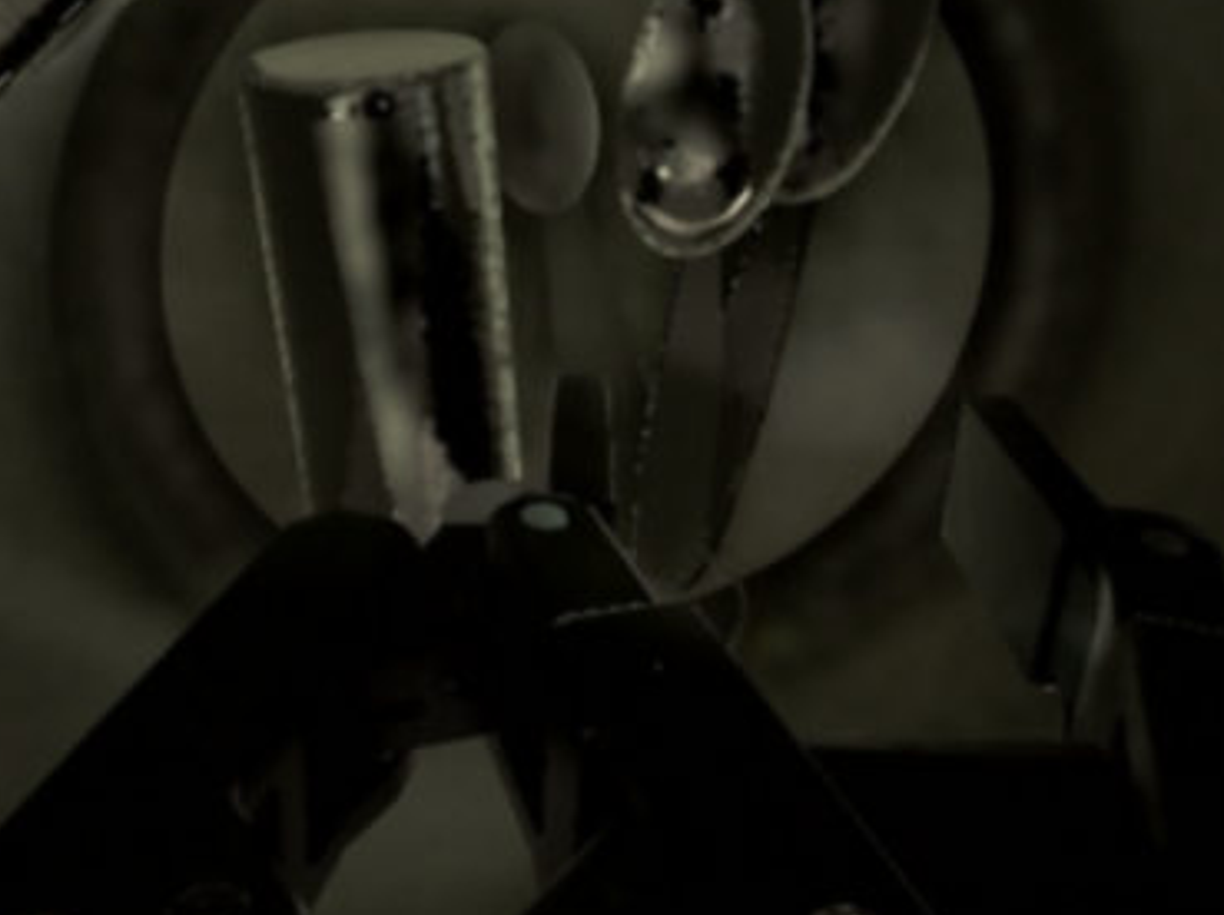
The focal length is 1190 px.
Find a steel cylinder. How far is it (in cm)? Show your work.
Location: (376, 223)
Opposite edges: (272, 307), (503, 269)
Apparent size = sqrt((503 - 272)^2 + (307 - 269)^2) = 234 px
Physical size: about 3.1 cm
Depth = focal length * physical size / apparent size = 1190 * 3.1 / 234 = 15.8 cm
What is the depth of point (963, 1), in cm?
18.1
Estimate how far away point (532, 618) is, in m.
0.106
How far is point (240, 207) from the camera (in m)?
0.174
